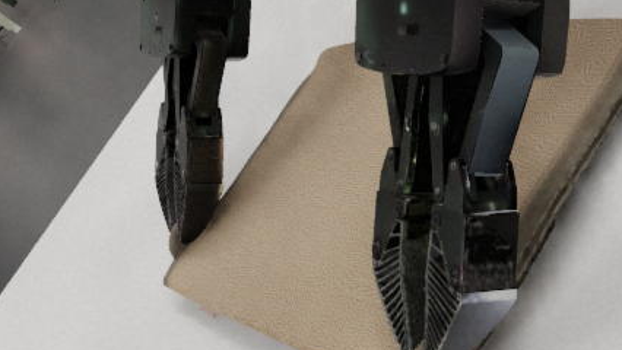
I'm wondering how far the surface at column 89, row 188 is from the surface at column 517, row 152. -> That's roughly 66.2 centimetres.
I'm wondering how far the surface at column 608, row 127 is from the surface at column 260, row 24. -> That's roughly 54.5 centimetres.
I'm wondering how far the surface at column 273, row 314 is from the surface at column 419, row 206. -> That's roughly 16.6 centimetres.
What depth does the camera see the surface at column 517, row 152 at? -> Somewhere near 49.8 centimetres.
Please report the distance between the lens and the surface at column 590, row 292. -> It's about 42.7 centimetres away.
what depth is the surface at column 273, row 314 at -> Roughly 57.9 centimetres.
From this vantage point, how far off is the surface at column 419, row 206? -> Maybe 44.1 centimetres.
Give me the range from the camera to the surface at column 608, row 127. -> 47.1 centimetres or so.
